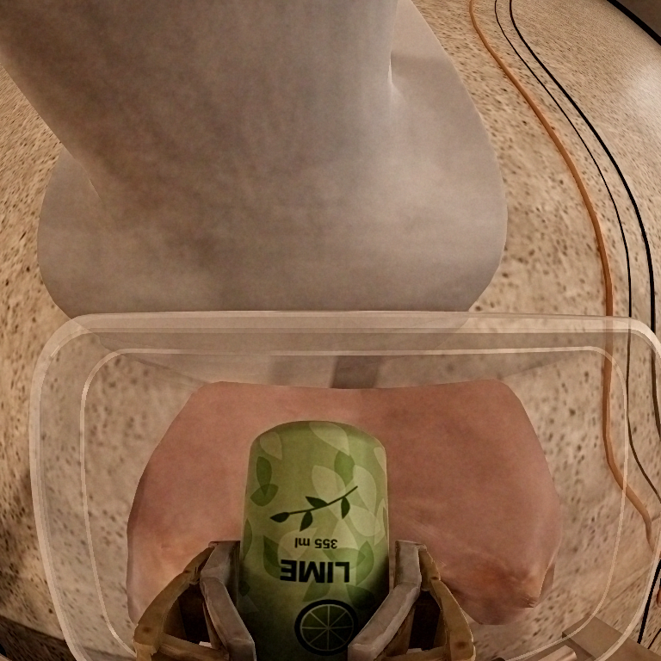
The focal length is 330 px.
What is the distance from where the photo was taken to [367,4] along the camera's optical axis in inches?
2.57

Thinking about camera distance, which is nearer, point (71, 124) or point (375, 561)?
point (71, 124)

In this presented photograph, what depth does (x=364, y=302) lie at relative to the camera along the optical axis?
0.205 metres

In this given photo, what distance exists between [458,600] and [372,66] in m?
0.407

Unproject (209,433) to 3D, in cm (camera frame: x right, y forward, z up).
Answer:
(-10.0, 25.2, -8.5)

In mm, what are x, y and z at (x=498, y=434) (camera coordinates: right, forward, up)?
(153, 263, -95)

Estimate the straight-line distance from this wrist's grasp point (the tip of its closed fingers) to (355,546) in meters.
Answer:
0.052

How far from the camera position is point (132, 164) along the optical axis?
9.5cm

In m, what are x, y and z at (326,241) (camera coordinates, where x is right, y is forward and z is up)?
(-0.002, 0.167, 0.046)

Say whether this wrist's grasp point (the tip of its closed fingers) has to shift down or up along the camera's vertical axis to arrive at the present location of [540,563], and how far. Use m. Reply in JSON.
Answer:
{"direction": "down", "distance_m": 0.079}

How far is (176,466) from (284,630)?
0.184 m

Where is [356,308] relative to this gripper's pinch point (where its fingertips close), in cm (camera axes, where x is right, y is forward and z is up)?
(2.3, 7.1, 12.7)

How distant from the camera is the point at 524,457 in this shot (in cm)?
24.7

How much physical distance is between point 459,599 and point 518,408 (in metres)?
0.203

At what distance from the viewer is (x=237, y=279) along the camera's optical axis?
17.5 centimetres

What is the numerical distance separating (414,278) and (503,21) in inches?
53.99

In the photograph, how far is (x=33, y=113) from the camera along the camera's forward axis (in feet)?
1.934

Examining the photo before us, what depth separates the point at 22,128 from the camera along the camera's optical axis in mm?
572

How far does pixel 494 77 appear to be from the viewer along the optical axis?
0.592m

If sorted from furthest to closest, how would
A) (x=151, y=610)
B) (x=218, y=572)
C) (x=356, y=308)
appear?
(x=356, y=308)
(x=218, y=572)
(x=151, y=610)

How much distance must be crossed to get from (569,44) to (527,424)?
1.595 metres

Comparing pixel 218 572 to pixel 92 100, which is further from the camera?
pixel 218 572

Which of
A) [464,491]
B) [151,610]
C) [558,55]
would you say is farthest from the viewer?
[558,55]

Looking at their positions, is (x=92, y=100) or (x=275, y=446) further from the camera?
(x=275, y=446)

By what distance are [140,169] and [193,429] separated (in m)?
0.215

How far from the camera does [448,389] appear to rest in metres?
0.302

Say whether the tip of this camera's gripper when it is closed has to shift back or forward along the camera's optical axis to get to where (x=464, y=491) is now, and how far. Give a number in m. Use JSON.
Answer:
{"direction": "forward", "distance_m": 0.098}
